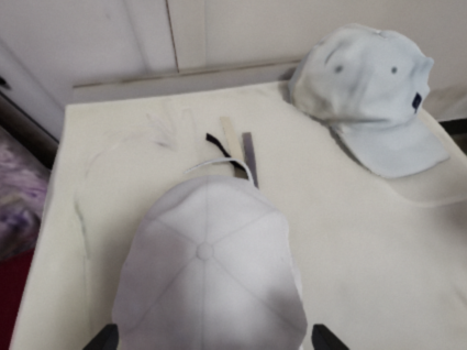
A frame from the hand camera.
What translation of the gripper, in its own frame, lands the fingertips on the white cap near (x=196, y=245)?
0.011 meters left, then 0.019 meters up, then 0.037 meters forward
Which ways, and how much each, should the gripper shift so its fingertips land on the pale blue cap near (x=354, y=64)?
0.204 meters right, then 0.174 meters up, then 0.240 meters forward
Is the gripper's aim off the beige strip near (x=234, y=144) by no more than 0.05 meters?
no
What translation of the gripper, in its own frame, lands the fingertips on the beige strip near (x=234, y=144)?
0.041 meters right, then 0.056 meters up, then 0.278 meters forward
